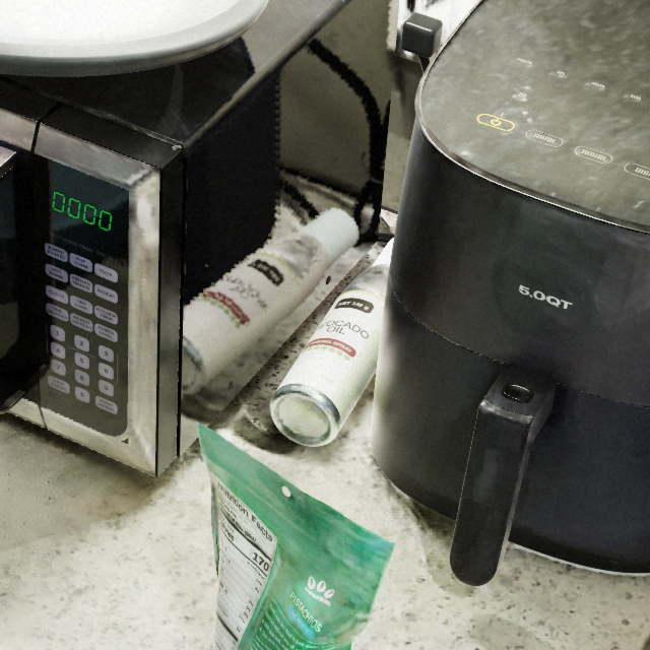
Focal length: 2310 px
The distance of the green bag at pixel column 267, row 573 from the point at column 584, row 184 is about 0.30 metres.
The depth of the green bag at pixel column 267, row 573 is 1.36 metres.
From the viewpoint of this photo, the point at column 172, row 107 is 1.44 metres away.
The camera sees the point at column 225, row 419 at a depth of 1.64 metres.
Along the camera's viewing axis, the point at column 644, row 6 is 1.53 metres out.
